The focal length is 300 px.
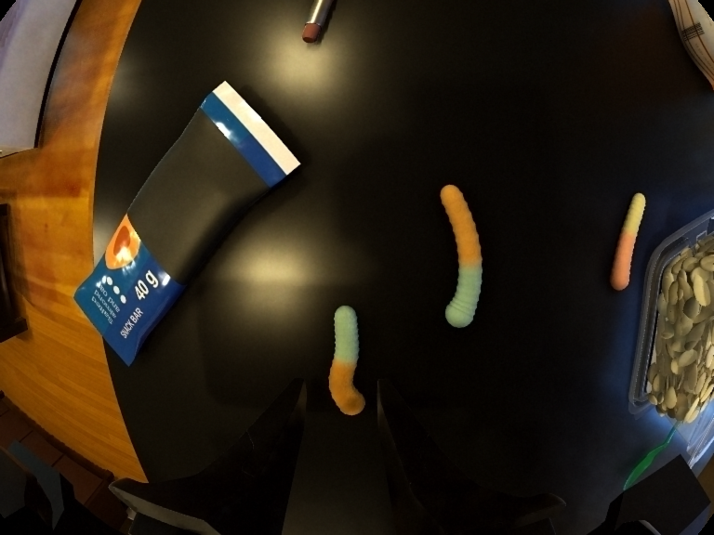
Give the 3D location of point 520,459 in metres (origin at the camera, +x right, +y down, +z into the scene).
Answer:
(0.104, 0.122, 0.142)

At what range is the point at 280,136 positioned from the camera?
10.8 centimetres

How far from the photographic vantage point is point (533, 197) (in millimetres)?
112

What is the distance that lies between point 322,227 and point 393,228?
0.092ft

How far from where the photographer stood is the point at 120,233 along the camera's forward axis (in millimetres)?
101

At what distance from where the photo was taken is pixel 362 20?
0.319 feet

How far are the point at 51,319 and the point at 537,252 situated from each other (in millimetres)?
1837

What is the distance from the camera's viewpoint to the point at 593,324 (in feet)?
0.408

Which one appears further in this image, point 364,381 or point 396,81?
point 364,381

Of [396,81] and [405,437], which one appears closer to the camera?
[405,437]

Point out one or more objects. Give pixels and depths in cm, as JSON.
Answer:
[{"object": "snack packet", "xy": [185, 207], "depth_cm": 9.8}, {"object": "clear rectangular container", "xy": [676, 327], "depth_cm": 9.5}, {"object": "pencil", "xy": [312, 25], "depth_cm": 9.2}, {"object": "gummy worm candy", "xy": [623, 246], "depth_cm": 10.9}]

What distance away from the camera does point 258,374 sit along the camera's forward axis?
128mm

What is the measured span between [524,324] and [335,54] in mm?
146

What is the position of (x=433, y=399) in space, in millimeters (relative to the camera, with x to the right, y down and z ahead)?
(37, 64, 131)

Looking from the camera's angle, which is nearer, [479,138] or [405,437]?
[405,437]

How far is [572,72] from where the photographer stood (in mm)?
99

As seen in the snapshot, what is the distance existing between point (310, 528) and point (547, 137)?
280 millimetres

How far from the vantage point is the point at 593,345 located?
12.7cm
